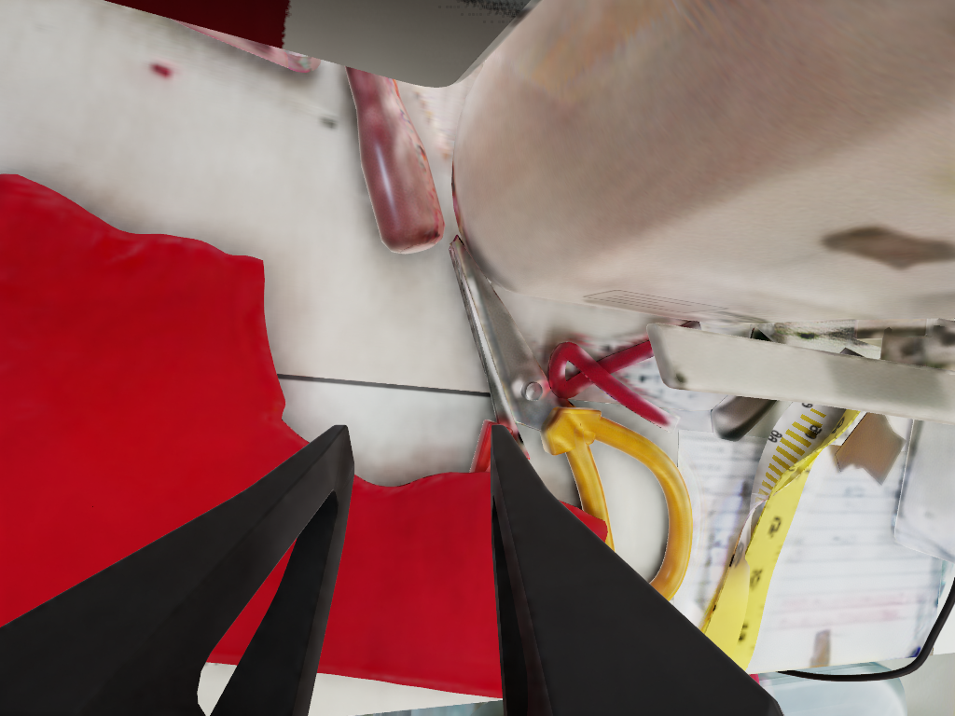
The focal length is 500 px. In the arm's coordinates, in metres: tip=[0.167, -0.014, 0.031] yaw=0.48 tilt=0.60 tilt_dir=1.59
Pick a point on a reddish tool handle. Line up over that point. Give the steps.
Reddish tool handle: pixel (399, 145)
Going straight down, the gripper lands at: (386, 408)
Offset right in the picture ≈ 0.002 m
Offset up in the picture ≈ 0.084 m
Picture right, in the arm's axes = (cos(yaw), sin(yaw)) = (cos(0.48), sin(0.48)) = (0.887, 0.462)
Picture up, in the arm's axes = (-sin(yaw), cos(yaw)) = (-0.462, 0.887)
Move = offset right · picture right + offset up · picture up = 0.002 · (0.887, 0.462) + 0.084 · (-0.462, 0.887) = (-0.037, 0.075) m
New position = tip + move = (0.167, -0.014) + (-0.037, 0.075) = (0.130, 0.061) m
Distance to move = √((-0.037)² + 0.075²) = 0.084 m
Lined up before the move (within 0.02 m)? 0.084 ≥ 0.02, so no
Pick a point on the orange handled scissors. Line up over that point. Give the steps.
Orange handled scissors: pixel (554, 414)
Going straight down, the gripper lands at: (386, 408)
Offset right in the picture ≈ 0.061 m
Offset up in the picture ≈ -0.004 m
Picture right, in the arm's axes = (cos(yaw), sin(yaw)) = (cos(0.48), sin(0.48)) = (0.887, 0.462)
Picture up, in the arm's axes = (-sin(yaw), cos(yaw)) = (-0.462, 0.887)
Move = offset right · picture right + offset up · picture up = 0.061 · (0.887, 0.462) + (-0.004) · (-0.462, 0.887) = (0.056, 0.025) m
New position = tip + move = (0.167, -0.014) + (0.056, 0.025) = (0.223, 0.011) m
Distance to move = √(0.056² + 0.025²) = 0.061 m
Lined up before the move (within 0.02 m)? 0.061 ≥ 0.02, so no
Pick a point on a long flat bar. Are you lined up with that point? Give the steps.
Long flat bar: pixel (720, 362)
Going straight down, the gripper lands at: (386, 408)
Offset right in the picture ≈ 0.072 m
Offset up in the picture ≈ 0.019 m
Picture right, in the arm's axes = (cos(yaw), sin(yaw)) = (cos(0.48), sin(0.48)) = (0.887, 0.462)
Picture up, in the arm's axes = (-sin(yaw), cos(yaw)) = (-0.462, 0.887)
Move = offset right · picture right + offset up · picture up = 0.072 · (0.887, 0.462) + 0.019 · (-0.462, 0.887) = (0.055, 0.050) m
New position = tip + move = (0.167, -0.014) + (0.055, 0.050) = (0.222, 0.036) m
Distance to move = √(0.055² + 0.050²) = 0.074 m
Lined up (within 0.02 m)? 0.074 ≥ 0.02, so no
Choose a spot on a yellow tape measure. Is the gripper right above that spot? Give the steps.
Yellow tape measure: pixel (793, 455)
Going straight down, the gripper lands at: (386, 408)
Offset right in the picture ≈ 0.167 m
Offset up in the picture ≈ -0.024 m
Picture right, in the arm's axes = (cos(yaw), sin(yaw)) = (cos(0.48), sin(0.48)) = (0.887, 0.462)
Picture up, in the arm's axes = (-sin(yaw), cos(yaw)) = (-0.462, 0.887)
Move = offset right · picture right + offset up · picture up = 0.167 · (0.887, 0.462) + (-0.024) · (-0.462, 0.887) = (0.159, 0.056) m
New position = tip + move = (0.167, -0.014) + (0.159, 0.056) = (0.326, 0.042) m
Distance to move = √(0.159² + 0.056²) = 0.169 m
Lined up (within 0.02 m)? 0.169 ≥ 0.02, so no
